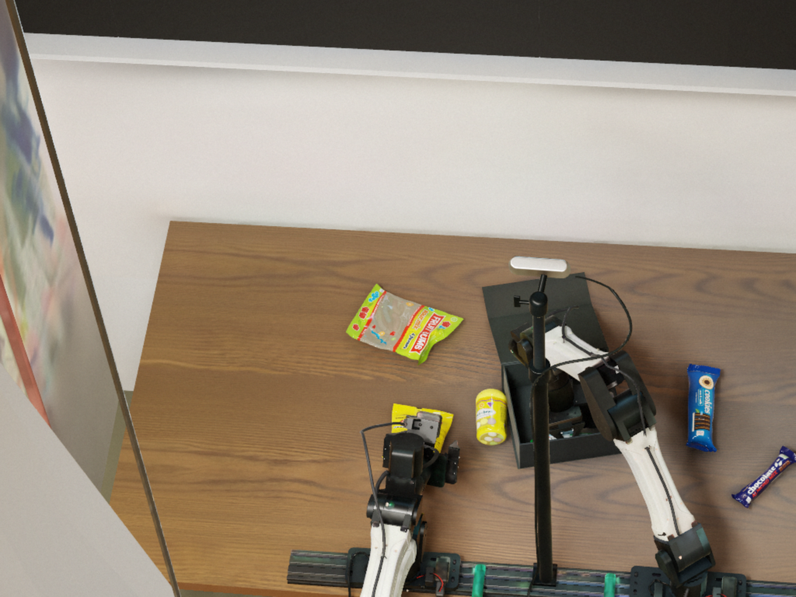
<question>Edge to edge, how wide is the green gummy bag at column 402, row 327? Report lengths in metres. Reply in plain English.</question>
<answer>I'd say 0.17 m.</answer>
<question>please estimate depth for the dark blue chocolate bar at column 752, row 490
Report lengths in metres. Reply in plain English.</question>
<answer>Around 4.13 m.</answer>
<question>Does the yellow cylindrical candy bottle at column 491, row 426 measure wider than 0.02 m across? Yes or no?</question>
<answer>yes</answer>
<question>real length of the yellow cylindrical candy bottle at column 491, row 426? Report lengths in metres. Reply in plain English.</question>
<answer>Estimated 0.10 m.</answer>
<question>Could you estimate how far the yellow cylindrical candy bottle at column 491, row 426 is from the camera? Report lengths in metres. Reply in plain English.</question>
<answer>The camera is 4.20 m from the yellow cylindrical candy bottle at column 491, row 426.</answer>
